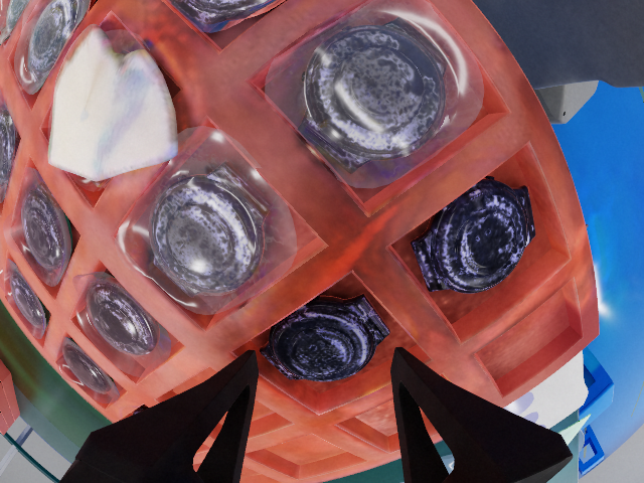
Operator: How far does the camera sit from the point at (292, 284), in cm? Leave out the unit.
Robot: 9.7
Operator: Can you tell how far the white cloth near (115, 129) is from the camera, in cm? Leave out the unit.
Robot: 6.7
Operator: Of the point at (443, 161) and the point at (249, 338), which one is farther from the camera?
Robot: point at (249, 338)
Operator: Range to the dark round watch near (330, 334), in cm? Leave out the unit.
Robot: 10.7
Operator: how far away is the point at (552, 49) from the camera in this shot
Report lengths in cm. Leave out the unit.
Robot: 16.2
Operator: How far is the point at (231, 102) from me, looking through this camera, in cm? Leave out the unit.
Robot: 7.6
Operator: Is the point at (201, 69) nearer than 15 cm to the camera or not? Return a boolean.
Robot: True
